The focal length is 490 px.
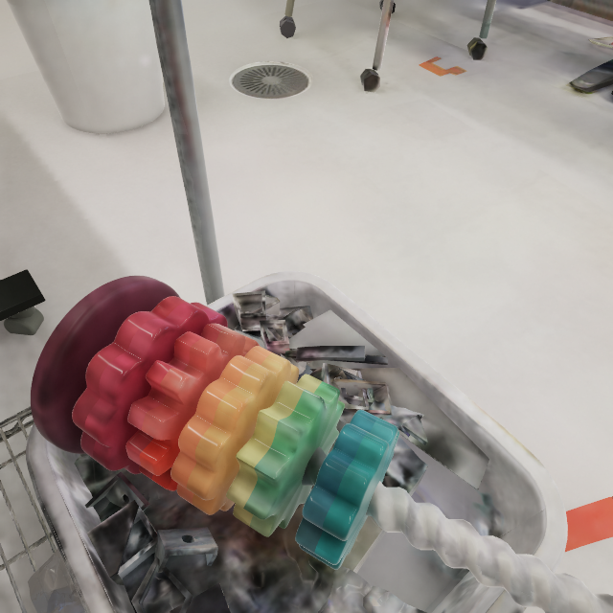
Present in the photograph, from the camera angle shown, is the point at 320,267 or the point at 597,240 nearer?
the point at 320,267

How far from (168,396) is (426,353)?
550mm

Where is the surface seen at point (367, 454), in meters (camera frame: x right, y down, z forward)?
(0.037, 0.090, 0.295)

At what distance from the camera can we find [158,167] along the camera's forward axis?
44.63 inches

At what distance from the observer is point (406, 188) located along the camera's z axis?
1.10 meters

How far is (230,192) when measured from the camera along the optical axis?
1074 millimetres

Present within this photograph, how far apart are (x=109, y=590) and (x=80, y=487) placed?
0.11 metres

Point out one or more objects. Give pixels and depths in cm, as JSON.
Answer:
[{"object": "stacking gear", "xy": [368, 448], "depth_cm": 29.6}, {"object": "rainbow coloured toy", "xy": [559, 593], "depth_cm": 27.4}]

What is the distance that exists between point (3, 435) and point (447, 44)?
1746 millimetres

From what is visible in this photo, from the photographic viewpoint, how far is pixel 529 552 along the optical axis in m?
0.35

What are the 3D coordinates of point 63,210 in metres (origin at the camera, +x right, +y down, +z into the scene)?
(-0.509, -0.202, 1.019)

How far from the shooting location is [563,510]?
1.190ft

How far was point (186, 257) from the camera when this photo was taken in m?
0.93

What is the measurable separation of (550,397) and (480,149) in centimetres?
71.6

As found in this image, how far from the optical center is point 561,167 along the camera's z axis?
1179mm

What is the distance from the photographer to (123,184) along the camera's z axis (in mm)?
1085

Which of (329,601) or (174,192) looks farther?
(174,192)

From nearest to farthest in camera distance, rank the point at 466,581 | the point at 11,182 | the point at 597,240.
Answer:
the point at 466,581, the point at 597,240, the point at 11,182
